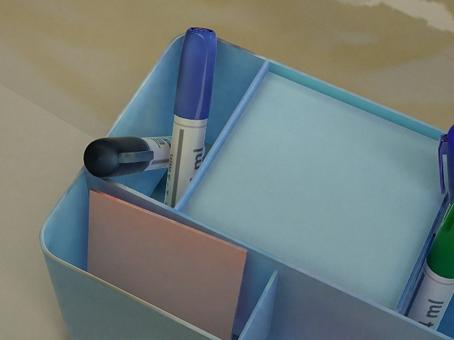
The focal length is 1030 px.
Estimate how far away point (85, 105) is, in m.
0.61
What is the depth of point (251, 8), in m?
0.65
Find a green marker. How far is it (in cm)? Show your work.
Position in the image: (437, 293)
Edges: (413, 286), (449, 302)
Apparent span = sqrt((449 - 413)^2 + (302 - 286)^2) = 39 px
Real span: about 1.7 cm
Depth = focal length * real span / apparent span = 1030 * 1.7 / 39 = 44.9 cm
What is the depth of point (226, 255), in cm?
44.7
